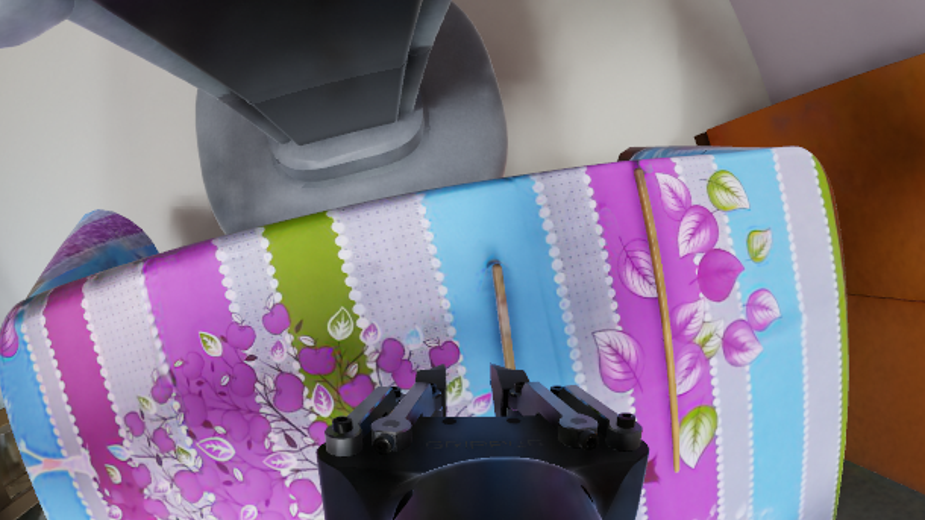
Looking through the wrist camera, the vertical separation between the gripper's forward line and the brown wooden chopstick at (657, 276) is 0.04 meters up.
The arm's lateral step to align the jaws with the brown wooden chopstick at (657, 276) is 0.14 meters to the right.
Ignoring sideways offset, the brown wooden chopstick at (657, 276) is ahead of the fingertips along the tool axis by 0.07 meters.
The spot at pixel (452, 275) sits 0.08 meters from the gripper's fingertips.
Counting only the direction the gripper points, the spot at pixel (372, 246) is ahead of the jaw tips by 0.06 meters.
